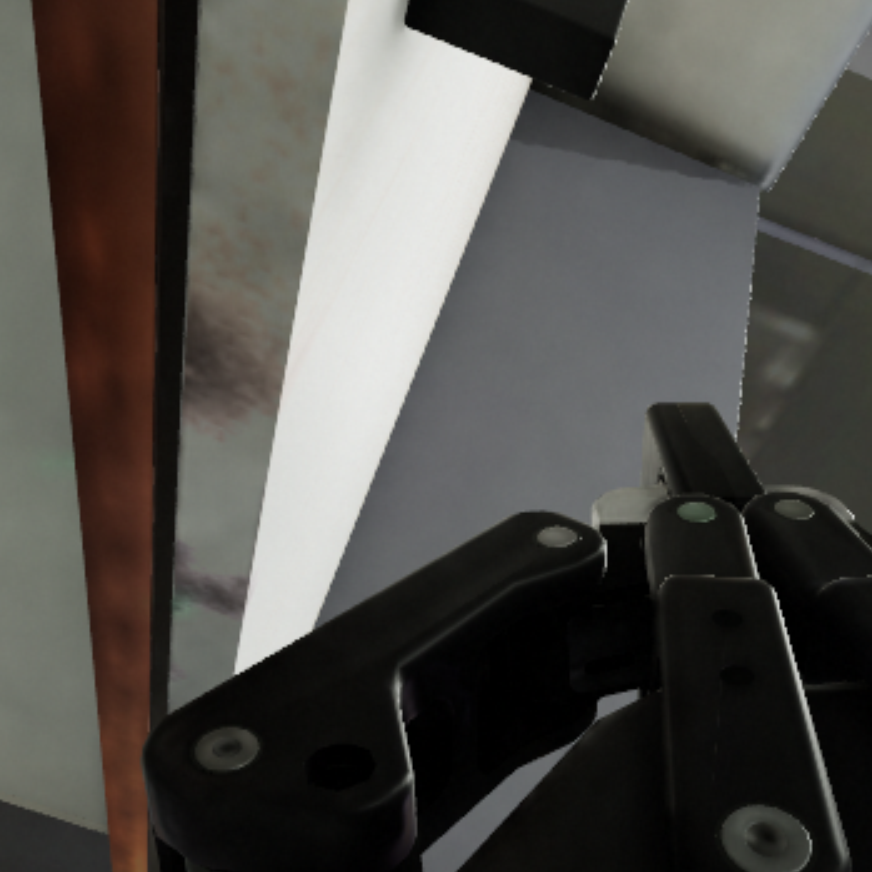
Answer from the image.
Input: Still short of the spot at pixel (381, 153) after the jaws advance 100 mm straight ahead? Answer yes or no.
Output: No
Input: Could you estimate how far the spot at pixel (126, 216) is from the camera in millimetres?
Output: 157 mm
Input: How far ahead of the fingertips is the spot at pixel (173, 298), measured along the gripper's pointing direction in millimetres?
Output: 21 mm
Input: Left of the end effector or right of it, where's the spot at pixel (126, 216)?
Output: Left
